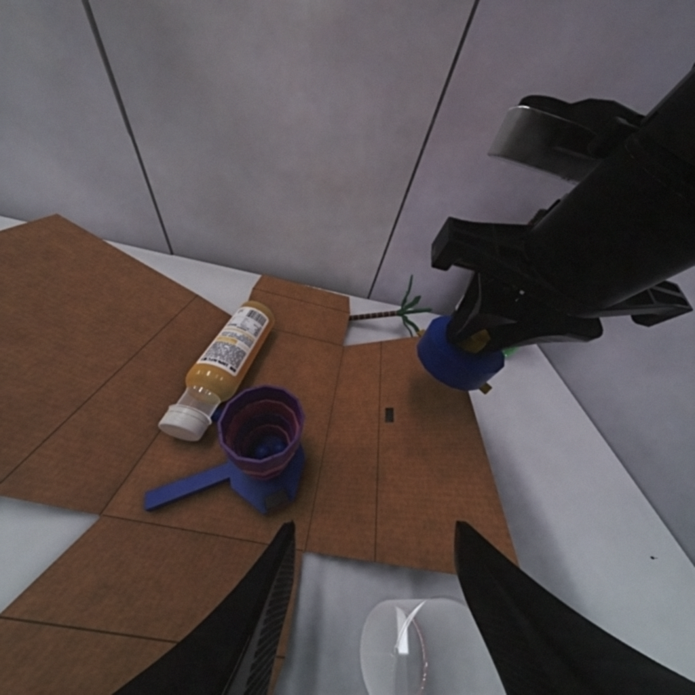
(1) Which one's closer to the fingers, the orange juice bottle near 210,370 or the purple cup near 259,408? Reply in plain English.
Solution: the purple cup
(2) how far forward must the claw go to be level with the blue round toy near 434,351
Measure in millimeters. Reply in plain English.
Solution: 91 millimetres along the approach axis.
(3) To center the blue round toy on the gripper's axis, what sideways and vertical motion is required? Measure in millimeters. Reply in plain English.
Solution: Needs 62 millimetres right and 85 millimetres up to point at the blue round toy.
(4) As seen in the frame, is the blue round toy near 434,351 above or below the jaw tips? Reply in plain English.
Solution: The blue round toy near 434,351 appears above the jaw tips in the frame.
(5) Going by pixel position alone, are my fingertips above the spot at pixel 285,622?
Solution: Yes.
